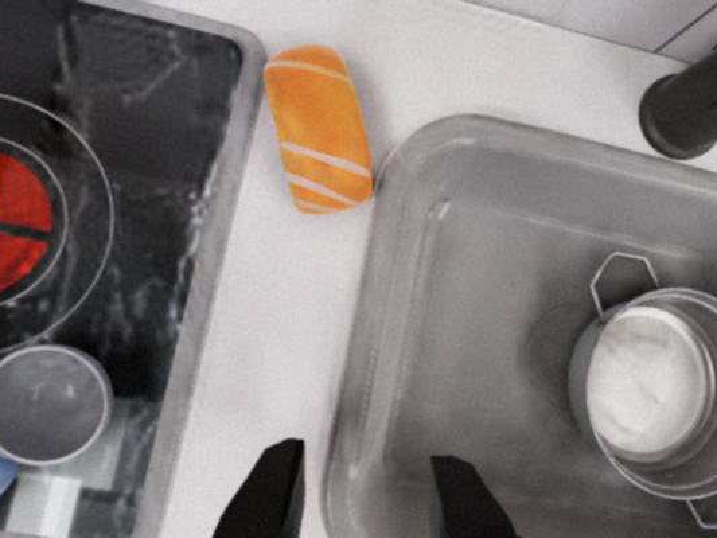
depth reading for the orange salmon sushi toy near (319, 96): 6.3 inches
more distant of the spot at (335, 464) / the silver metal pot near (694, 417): The silver metal pot near (694, 417)
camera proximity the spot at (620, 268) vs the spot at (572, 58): The spot at (572, 58)
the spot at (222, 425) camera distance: 6.8 inches
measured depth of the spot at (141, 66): 7.0 inches
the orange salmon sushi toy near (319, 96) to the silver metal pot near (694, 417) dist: 10.2 inches
